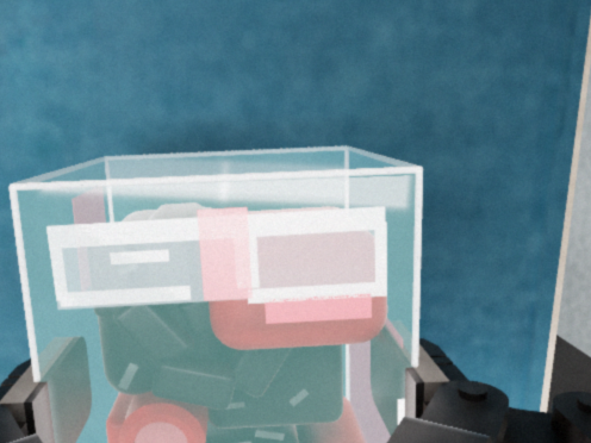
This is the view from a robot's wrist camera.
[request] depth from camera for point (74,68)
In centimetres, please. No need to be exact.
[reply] 20
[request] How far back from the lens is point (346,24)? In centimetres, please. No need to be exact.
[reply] 21
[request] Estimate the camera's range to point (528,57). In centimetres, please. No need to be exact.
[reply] 22
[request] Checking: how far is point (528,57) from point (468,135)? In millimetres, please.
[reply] 34
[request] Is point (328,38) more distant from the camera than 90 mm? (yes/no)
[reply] yes
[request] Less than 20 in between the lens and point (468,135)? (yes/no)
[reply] yes
